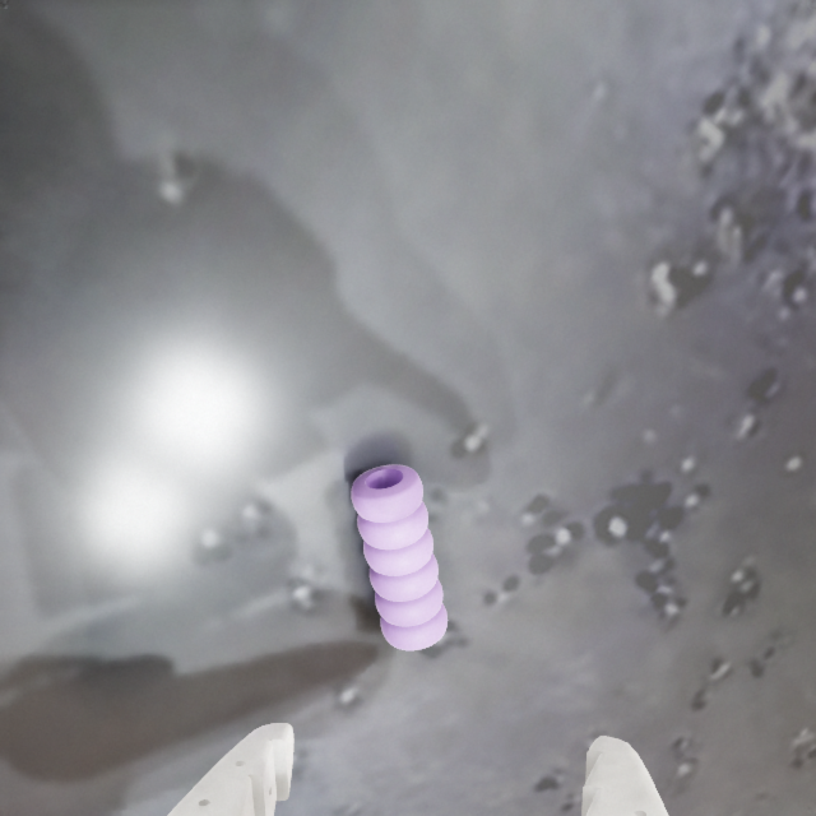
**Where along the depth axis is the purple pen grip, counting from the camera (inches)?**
7.3 inches

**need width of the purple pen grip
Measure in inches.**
0.5 inches

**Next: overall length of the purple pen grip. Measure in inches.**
1.5 inches

